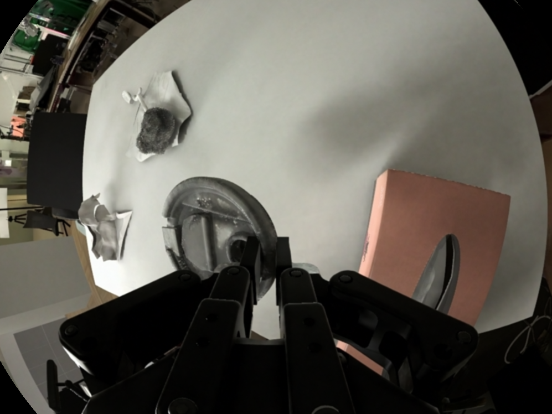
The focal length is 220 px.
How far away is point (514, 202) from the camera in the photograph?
0.172m

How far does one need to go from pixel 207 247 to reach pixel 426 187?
0.155 meters

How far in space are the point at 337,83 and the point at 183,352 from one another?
32.0cm

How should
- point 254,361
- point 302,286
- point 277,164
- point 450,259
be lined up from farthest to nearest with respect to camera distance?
point 277,164
point 450,259
point 302,286
point 254,361

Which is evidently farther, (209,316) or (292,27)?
(292,27)

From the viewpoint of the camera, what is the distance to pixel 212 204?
125 mm

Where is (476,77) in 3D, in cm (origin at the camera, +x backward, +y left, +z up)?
(-17.8, -29.2, 19.0)

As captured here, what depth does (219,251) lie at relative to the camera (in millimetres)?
134

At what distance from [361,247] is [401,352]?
0.215m

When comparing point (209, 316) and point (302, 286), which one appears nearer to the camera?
point (209, 316)

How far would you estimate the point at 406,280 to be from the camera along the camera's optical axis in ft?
0.443

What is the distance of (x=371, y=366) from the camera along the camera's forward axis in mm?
144

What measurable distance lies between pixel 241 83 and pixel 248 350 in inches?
14.23

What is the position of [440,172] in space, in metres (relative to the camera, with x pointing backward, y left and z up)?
(-0.219, -0.209, 0.044)

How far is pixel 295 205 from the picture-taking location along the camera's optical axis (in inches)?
11.49

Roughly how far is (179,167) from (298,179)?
225mm

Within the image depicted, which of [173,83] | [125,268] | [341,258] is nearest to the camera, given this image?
[341,258]

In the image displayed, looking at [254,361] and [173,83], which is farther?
[173,83]

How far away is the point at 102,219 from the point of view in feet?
1.436

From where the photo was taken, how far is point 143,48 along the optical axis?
1.408 ft

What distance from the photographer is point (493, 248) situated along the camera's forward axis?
107mm

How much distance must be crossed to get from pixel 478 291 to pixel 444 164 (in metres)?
0.169

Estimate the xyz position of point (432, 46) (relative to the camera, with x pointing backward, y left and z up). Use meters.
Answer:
(-0.200, -0.231, 0.237)
